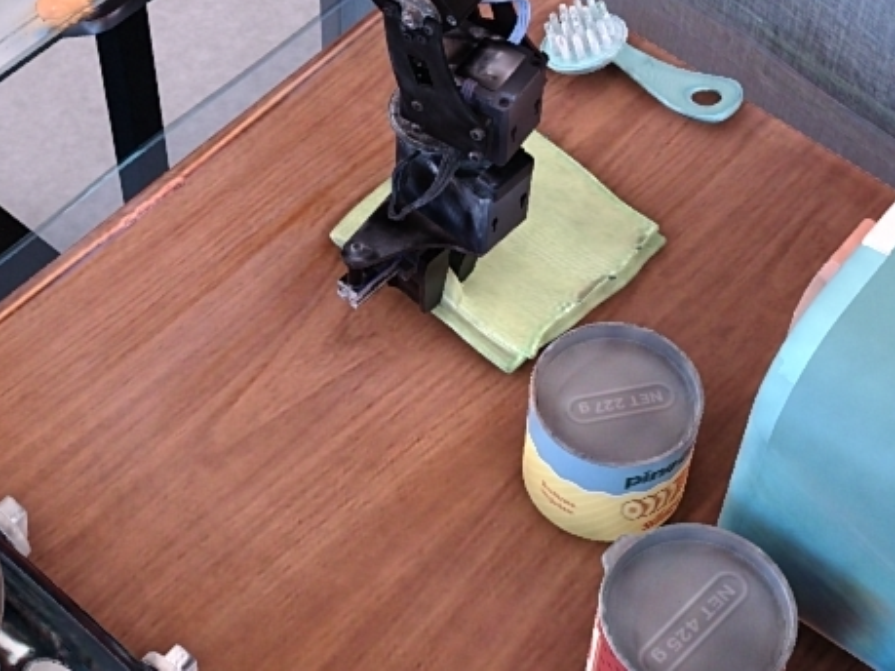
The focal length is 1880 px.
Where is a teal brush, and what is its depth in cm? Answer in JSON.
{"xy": [583, 51], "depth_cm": 86.5}
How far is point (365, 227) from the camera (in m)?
0.72
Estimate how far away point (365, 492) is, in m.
0.74
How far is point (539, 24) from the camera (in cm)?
90.3
